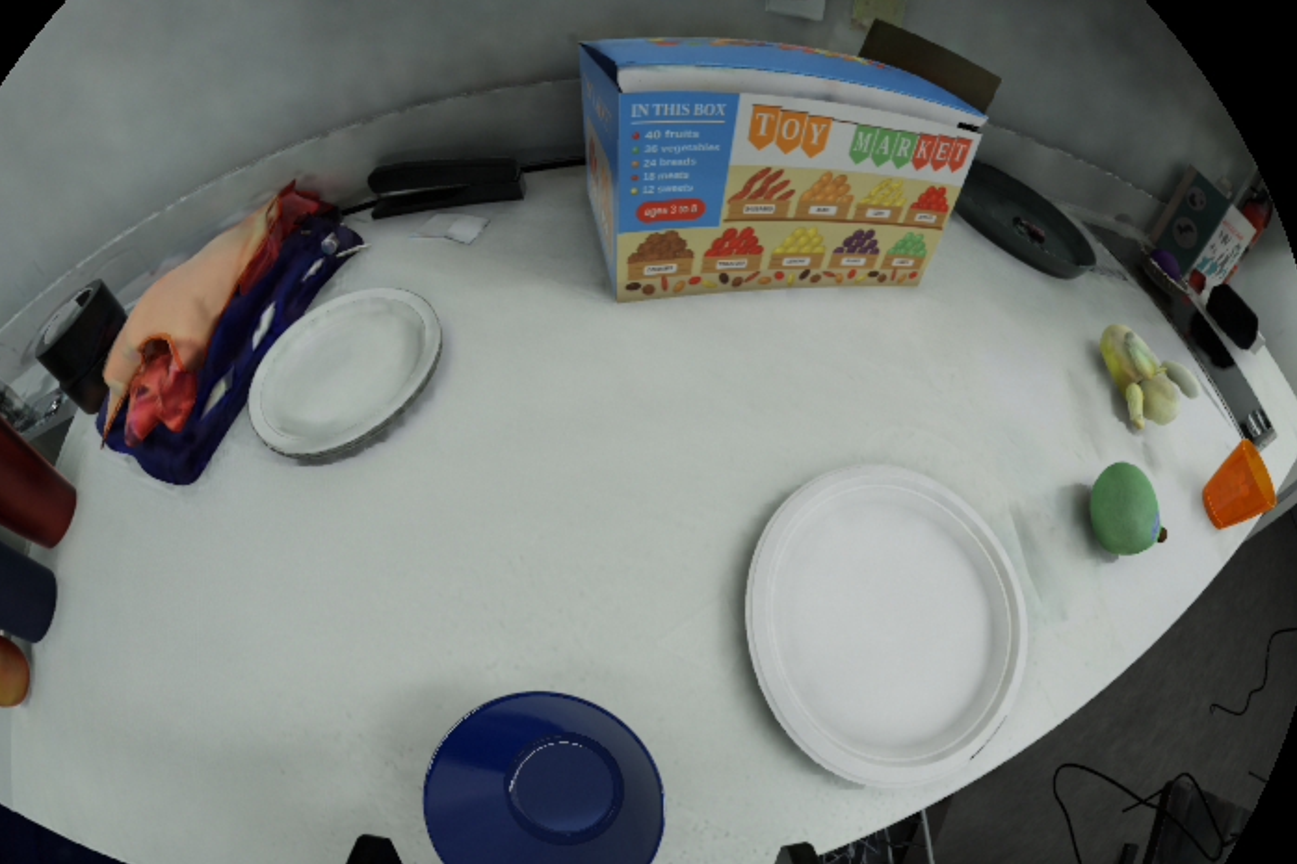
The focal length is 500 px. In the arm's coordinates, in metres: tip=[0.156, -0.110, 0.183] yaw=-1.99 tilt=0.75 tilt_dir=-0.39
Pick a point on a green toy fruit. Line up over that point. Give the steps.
Green toy fruit: pixel (1125, 493)
Spot straight below the gripper: (601, 792)
Error right in the picture ≈ 0.349 m
Error up in the picture ≈ 0.117 m
Picture right, in the arm's axes = (cos(yaw), sin(yaw)) = (cos(-1.99), sin(-1.99)) = (-0.407, -0.913)
Picture up, in the arm's axes = (-sin(yaw), cos(yaw)) = (0.913, -0.407)
Move = error right × picture right + error up × picture up = 0.349 × (-0.407, -0.913) + 0.117 × (0.913, -0.407) = (-0.035, -0.366) m
New position = tip + move = (0.156, -0.110) + (-0.035, -0.366) = (0.121, -0.476) m
Distance to move = √((-0.035)² + (-0.366)²) = 0.368 m
Lined up before moving (within 0.02 m)? 0.368 ≥ 0.02, so no
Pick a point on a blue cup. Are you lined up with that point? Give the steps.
Blue cup: pixel (569, 770)
Spot straight below the gripper: (601, 792)
Error right in the picture ≈ -0.014 m
Error up in the picture ≈ 0.010 m
Picture right, in the arm's axes = (cos(yaw), sin(yaw)) = (cos(-1.99), sin(-1.99)) = (-0.407, -0.913)
Picture up, in the arm's axes = (-sin(yaw), cos(yaw)) = (0.913, -0.407)
Move = error right × picture right + error up × picture up = -0.014 × (-0.407, -0.913) + 0.010 × (0.913, -0.407) = (0.015, 0.009) m
New position = tip + move = (0.156, -0.110) + (0.015, 0.009) = (0.171, -0.101) m
Distance to move = √(0.015² + 0.009²) = 0.017 m
Lined up (within 0.02 m)? 0.017 < 0.02, so yes
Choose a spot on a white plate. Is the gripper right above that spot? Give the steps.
White plate: pixel (846, 606)
Spot straight below the gripper: (601, 792)
Error right in the picture ≈ 0.127 m
Error up in the picture ≈ 0.083 m
Picture right, in the arm's axes = (cos(yaw), sin(yaw)) = (cos(-1.99), sin(-1.99)) = (-0.407, -0.913)
Picture up, in the arm's axes = (-sin(yaw), cos(yaw)) = (0.913, -0.407)
Move = error right × picture right + error up × picture up = 0.127 × (-0.407, -0.913) + 0.083 × (0.913, -0.407) = (0.024, -0.150) m
New position = tip + move = (0.156, -0.110) + (0.024, -0.150) = (0.180, -0.260) m
Distance to move = √(0.024² + (-0.150)²) = 0.152 m
Lined up (within 0.02 m)? 0.152 ≥ 0.02, so no
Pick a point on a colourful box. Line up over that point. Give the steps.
Colourful box: pixel (694, 197)
Spot straight below the gripper: (601, 792)
Error right in the picture ≈ 0.061 m
Error up in the picture ≈ 0.318 m
Picture right, in the arm's axes = (cos(yaw), sin(yaw)) = (cos(-1.99), sin(-1.99)) = (-0.407, -0.913)
Picture up, in the arm's axes = (-sin(yaw), cos(yaw)) = (0.913, -0.407)
Move = error right × picture right + error up × picture up = 0.061 × (-0.407, -0.913) + 0.318 × (0.913, -0.407) = (0.266, -0.185) m
New position = tip + move = (0.156, -0.110) + (0.266, -0.185) = (0.422, -0.295) m
Distance to move = √(0.266² + (-0.185)²) = 0.324 m
Lined up before moving (within 0.02 m)? 0.324 ≥ 0.02, so no
